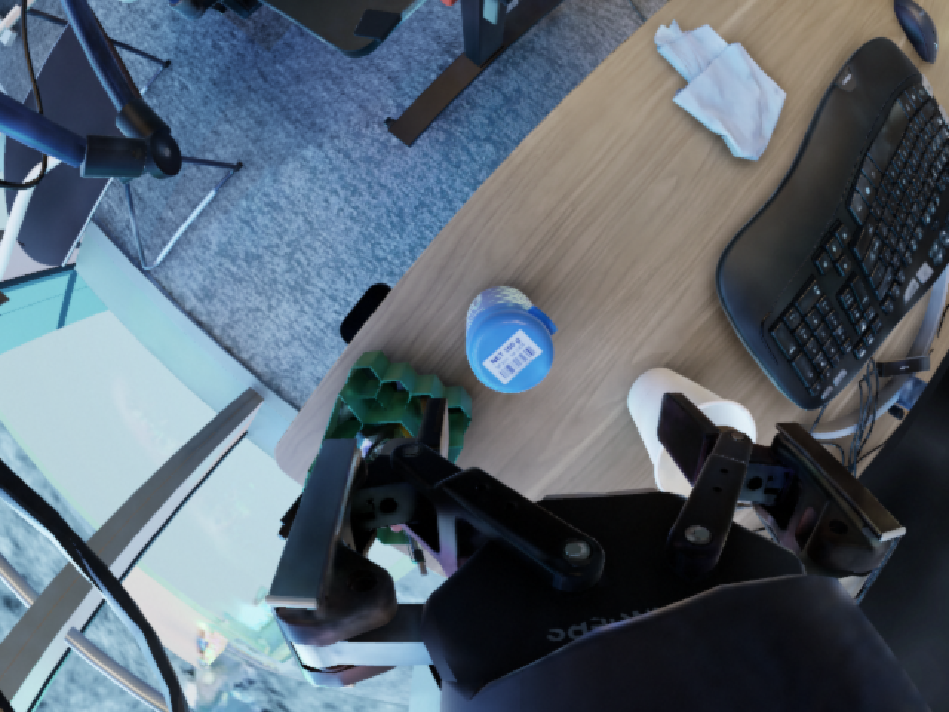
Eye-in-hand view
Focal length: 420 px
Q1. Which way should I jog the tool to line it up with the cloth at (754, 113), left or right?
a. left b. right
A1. b

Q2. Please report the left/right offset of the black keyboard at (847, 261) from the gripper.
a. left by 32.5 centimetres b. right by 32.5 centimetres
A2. b

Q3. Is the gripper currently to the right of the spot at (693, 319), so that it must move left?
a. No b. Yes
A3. a

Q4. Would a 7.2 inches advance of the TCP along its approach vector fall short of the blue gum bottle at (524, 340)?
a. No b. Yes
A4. a

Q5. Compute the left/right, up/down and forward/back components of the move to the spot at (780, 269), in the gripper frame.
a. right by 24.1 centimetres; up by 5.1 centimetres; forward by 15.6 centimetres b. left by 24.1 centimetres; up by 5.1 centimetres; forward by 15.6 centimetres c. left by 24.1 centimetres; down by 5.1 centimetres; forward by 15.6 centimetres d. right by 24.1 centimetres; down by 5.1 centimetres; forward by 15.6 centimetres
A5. a

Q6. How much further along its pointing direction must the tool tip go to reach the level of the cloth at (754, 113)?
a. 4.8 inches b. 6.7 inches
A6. b

